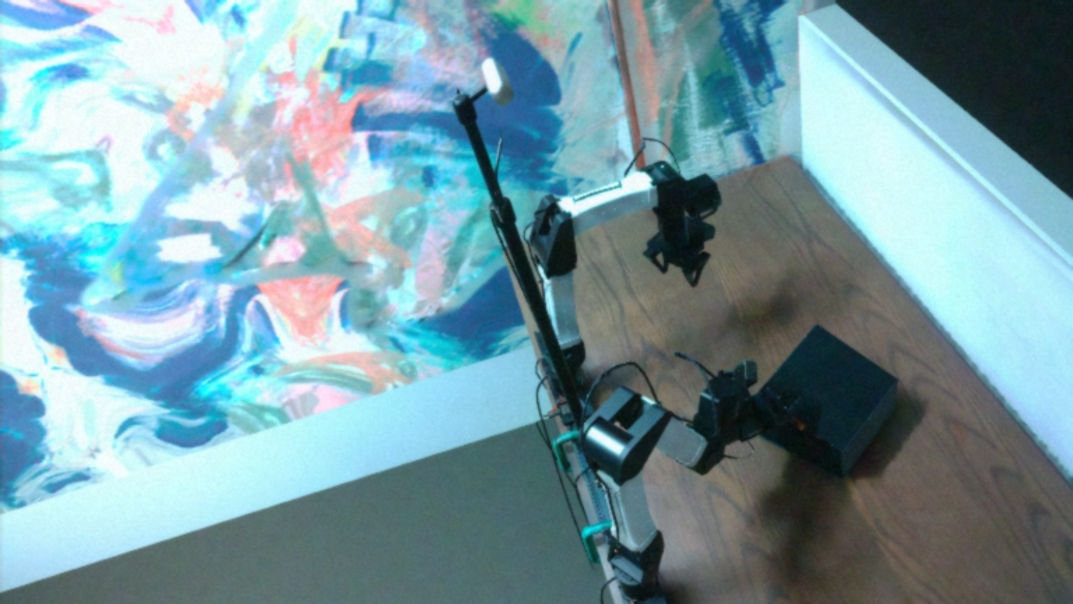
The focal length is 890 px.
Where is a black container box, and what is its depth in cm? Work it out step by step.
Position in the image: (834, 399)
Endpoints: (790, 452), (859, 353)
Size in pixels = √((859 - 790)² + (452 - 353)²) = 121 px
Physical size ≈ 23.1 cm
Distance from the camera = focal length × physical size / size in pixels = 890 × 23.1 / 121 = 169.9 cm
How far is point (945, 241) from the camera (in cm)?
178.3
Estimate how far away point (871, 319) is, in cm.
191.5
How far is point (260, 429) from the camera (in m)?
2.656
